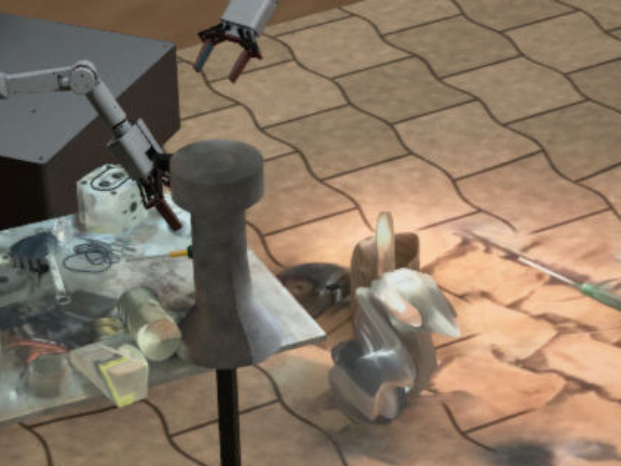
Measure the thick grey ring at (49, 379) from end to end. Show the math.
True size ≈ 7.6 cm
Edges: (26, 375), (72, 375)
Size in the image = 72 - 26 = 46 px
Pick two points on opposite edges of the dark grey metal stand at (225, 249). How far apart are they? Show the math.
True size ≈ 38.0 cm
Edges: (221, 139), (230, 368)
Size in the image = √((230 - 221)² + (368 - 139)²) = 229 px
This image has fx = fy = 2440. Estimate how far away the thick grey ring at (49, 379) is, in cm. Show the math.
Distance = focal length × true size / size in the image = 2440 × 7.6 / 46 = 403.1 cm
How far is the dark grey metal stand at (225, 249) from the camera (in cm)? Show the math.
Distance = focal length × true size / size in the image = 2440 × 38.0 / 229 = 404.9 cm
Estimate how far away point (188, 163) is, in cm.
396.1
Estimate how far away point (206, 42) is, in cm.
473.5
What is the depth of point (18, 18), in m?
5.12
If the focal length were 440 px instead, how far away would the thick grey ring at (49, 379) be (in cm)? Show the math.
Distance = focal length × true size / size in the image = 440 × 7.6 / 46 = 72.7 cm
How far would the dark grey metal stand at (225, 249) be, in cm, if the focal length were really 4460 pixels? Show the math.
Distance = focal length × true size / size in the image = 4460 × 38.0 / 229 = 740.1 cm
